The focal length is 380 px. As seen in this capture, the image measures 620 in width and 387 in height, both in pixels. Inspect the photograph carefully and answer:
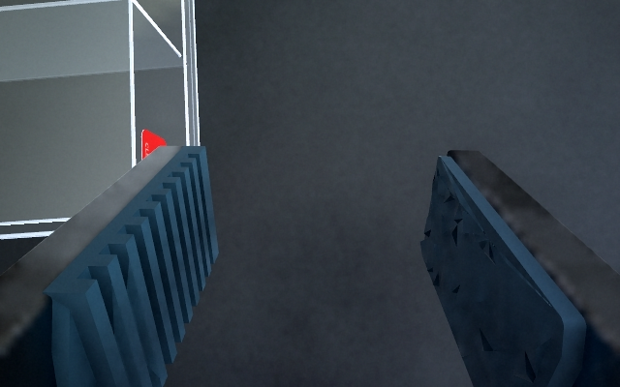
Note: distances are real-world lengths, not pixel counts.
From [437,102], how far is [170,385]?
165 millimetres

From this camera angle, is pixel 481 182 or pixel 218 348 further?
pixel 218 348

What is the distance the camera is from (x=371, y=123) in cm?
16.6

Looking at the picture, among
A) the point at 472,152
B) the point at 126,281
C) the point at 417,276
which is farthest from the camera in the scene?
the point at 417,276

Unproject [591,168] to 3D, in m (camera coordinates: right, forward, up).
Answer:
(0.118, 0.160, 0.010)

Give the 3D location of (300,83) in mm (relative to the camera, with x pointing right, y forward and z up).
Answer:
(-4, 169, 49)

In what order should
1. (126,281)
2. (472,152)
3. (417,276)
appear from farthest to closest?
(417,276)
(472,152)
(126,281)

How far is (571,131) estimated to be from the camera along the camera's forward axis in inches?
6.36

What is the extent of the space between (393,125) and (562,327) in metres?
0.139

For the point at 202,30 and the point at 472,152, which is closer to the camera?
the point at 472,152

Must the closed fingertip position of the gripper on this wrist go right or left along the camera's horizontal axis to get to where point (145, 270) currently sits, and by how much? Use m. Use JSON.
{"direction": "left", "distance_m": 0.022}

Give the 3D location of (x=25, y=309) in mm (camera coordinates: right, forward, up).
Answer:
(-25, 33, -10)

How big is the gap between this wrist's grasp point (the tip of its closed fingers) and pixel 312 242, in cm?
8.8

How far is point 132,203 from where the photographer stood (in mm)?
50

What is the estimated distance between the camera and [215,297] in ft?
0.530

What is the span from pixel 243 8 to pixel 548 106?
141 mm

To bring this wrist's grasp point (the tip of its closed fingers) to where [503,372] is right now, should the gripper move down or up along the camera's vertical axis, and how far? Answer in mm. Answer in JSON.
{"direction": "down", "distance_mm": 18}

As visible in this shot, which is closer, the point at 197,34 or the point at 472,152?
the point at 472,152

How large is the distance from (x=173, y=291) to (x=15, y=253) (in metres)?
0.156

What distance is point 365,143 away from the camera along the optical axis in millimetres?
165

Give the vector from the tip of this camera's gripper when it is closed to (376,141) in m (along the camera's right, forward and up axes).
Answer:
(0.027, 0.089, 0.025)

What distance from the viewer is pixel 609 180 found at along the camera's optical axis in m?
0.159

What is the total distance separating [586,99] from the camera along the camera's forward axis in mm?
163

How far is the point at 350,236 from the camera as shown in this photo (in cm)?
16.1

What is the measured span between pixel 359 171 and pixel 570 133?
90mm

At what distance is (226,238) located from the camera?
164mm
